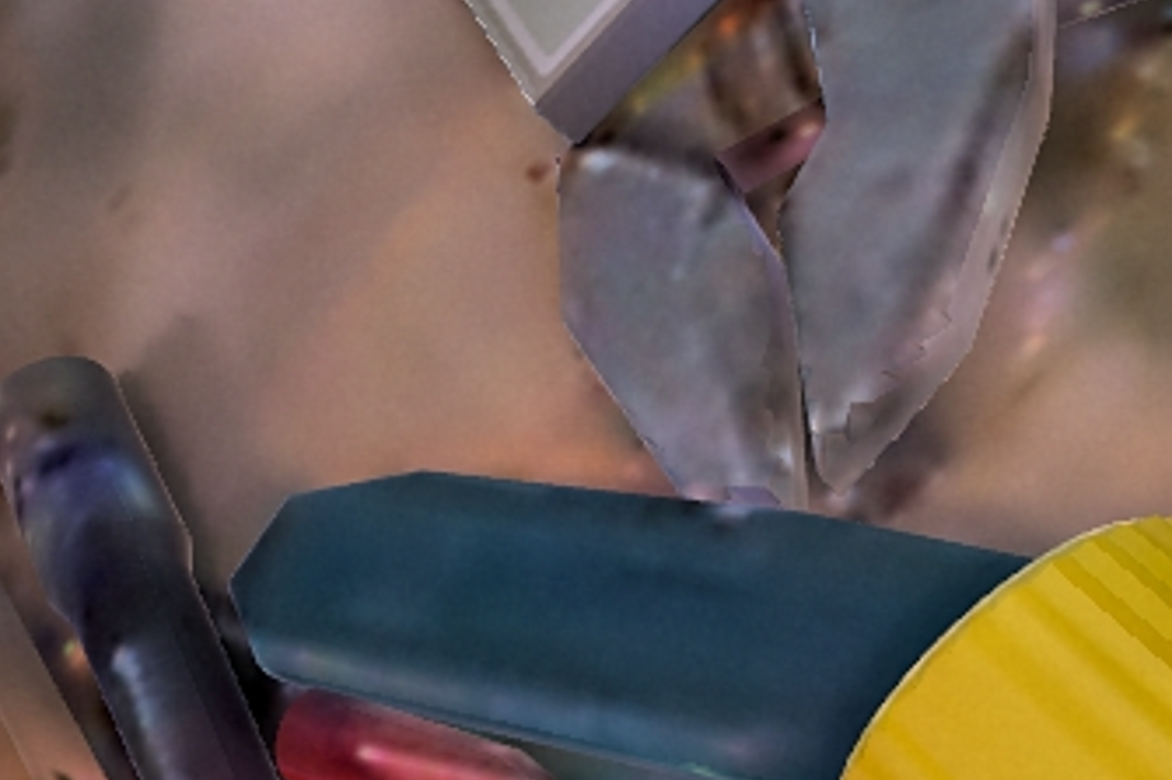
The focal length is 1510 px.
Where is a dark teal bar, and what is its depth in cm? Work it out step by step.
Position in the image: (481, 575)
Edges: (594, 754), (647, 493)
Size in pixels = √((647 - 594)² + (754 - 493)²) = 266 px
Real size ≈ 2.4 cm
Distance from the camera = focal length · real size / size in pixels = 1510 · 2.4 / 266 = 13.6 cm
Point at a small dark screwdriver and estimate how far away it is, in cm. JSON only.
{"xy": [148, 620], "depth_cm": 15.8}
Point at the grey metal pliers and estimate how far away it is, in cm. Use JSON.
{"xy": [673, 313], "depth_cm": 14.6}
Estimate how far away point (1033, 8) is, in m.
0.132
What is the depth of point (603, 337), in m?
0.149
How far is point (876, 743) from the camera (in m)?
0.086
